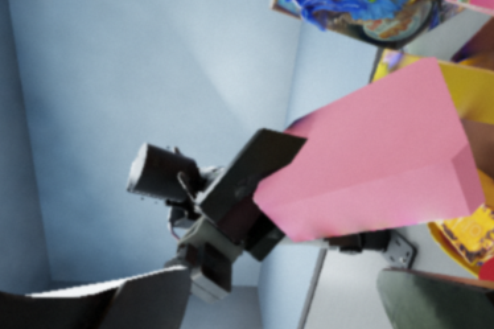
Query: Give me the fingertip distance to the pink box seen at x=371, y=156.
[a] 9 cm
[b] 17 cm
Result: [a]
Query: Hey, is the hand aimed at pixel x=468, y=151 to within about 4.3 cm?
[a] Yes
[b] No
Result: [b]
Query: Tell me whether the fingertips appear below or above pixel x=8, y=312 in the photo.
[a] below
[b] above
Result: [b]
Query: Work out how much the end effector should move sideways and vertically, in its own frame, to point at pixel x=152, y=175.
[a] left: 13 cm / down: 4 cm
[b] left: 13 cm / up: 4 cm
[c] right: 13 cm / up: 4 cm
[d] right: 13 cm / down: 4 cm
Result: [a]
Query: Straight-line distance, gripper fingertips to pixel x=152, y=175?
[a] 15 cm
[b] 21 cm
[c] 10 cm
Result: [b]
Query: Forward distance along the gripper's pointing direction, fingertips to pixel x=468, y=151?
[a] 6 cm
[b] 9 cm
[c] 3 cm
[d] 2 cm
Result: [c]
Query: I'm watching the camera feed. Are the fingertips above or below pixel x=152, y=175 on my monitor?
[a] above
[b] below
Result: [b]
